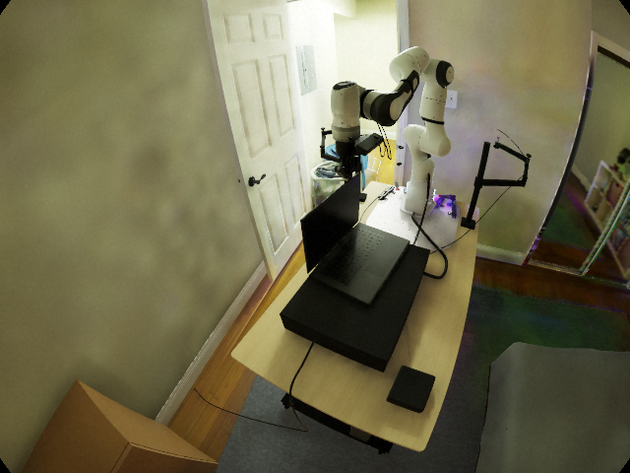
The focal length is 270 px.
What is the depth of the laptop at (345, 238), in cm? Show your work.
True span ≈ 32.8 cm
Opposite edges: (318, 204), (383, 284)
Span in the image = √((383 − 318)² + (284 − 204)²) = 103 px
Depth = focal length × true span ÷ span in the image = 270 × 32.8 ÷ 103 = 86.0 cm
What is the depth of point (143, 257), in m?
1.064
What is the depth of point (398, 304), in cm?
77.2
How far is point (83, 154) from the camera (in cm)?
68.9
